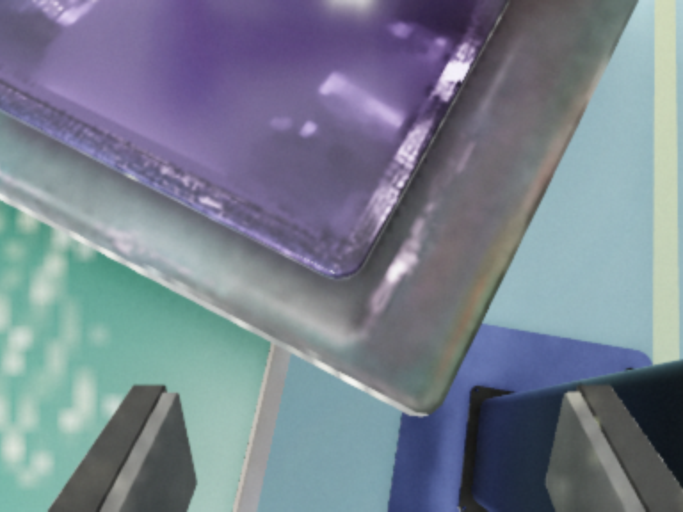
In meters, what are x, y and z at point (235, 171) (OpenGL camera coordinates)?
(-0.031, 0.025, -0.150)

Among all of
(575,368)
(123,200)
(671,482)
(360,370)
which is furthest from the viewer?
(575,368)

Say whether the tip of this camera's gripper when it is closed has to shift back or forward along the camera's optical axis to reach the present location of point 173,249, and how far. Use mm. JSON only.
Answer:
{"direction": "forward", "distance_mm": 42}

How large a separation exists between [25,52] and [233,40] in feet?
0.216

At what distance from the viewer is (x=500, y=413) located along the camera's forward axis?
706 millimetres

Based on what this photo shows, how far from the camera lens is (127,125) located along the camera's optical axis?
15.7 centimetres

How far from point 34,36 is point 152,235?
79 millimetres

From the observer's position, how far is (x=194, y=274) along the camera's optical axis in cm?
14.9

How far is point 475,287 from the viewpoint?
0.143m

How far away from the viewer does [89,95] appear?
6.34 inches

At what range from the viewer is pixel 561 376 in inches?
34.11

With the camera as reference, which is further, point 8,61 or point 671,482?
point 8,61

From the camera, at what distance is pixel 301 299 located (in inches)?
5.70

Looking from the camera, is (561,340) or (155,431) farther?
(561,340)

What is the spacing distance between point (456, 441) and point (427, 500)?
10.3 cm

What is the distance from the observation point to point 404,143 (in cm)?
15.0

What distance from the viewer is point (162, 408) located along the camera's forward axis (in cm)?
10.2

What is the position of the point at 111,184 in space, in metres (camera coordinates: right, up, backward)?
(-0.070, 0.022, -0.160)

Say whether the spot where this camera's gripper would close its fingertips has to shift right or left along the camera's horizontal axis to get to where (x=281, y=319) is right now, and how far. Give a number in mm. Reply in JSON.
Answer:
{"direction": "left", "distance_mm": 23}

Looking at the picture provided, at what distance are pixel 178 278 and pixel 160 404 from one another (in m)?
0.053

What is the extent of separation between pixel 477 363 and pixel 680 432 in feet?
1.970

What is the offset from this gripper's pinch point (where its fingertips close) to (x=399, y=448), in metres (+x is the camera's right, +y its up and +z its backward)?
(0.090, -0.281, -0.735)

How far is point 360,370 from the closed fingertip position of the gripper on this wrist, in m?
0.029

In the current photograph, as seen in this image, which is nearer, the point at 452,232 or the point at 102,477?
the point at 102,477

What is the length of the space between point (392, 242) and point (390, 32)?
0.069 meters

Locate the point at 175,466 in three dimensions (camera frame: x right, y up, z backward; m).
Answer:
(-0.033, -0.042, -0.104)

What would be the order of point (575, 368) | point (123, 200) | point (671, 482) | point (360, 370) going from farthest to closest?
point (575, 368), point (123, 200), point (360, 370), point (671, 482)
